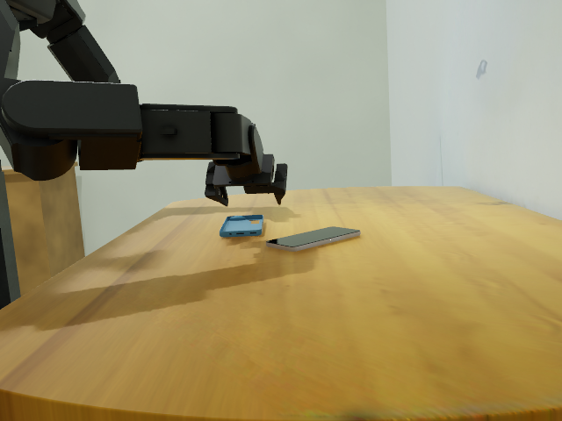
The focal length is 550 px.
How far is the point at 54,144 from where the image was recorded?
0.687 metres

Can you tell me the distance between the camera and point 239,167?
0.897 meters

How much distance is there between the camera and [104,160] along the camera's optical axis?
0.749m

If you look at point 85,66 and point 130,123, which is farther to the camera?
point 85,66

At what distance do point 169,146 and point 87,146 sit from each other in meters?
0.114

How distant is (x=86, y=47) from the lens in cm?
123.9

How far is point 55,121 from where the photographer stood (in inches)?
26.72

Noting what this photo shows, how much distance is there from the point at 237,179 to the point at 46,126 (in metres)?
0.342

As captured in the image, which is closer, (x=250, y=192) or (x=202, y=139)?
(x=202, y=139)

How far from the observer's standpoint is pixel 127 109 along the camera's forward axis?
72.2cm

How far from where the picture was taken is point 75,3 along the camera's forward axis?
48.58 inches

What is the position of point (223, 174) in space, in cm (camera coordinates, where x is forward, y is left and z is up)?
(95.5, 10.1, 6.4)

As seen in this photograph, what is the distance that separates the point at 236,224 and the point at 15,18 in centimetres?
54.2

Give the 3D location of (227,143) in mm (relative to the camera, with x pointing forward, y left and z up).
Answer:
(807, 79, 99)

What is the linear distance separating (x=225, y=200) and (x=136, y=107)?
0.331 meters

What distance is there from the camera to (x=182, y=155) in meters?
0.788

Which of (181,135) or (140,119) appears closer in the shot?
(140,119)
